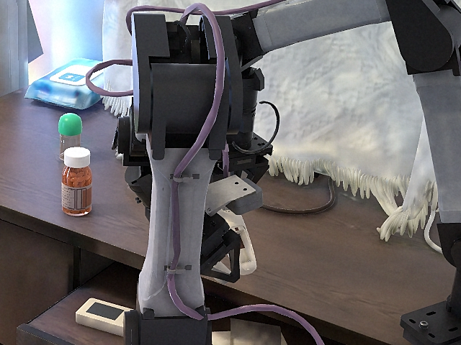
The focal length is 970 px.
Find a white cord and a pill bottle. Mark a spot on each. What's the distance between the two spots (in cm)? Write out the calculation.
White cord: pixel (428, 226), depth: about 156.3 cm
Pill bottle: pixel (73, 195), depth: about 150.3 cm
Gap across the image: about 56.6 cm
Depth gap = 156.3 - 150.3 = 6.0 cm
Straight-line distance = sqrt(gap across the image^2 + depth gap^2) = sqrt(56.6^2 + 6.0^2) = 56.9 cm
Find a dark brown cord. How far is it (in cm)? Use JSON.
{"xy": [287, 211], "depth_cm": 157.8}
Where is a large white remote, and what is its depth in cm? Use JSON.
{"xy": [93, 310], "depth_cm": 146.4}
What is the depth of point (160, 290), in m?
0.94
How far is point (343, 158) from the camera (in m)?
1.63
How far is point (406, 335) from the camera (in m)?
1.25
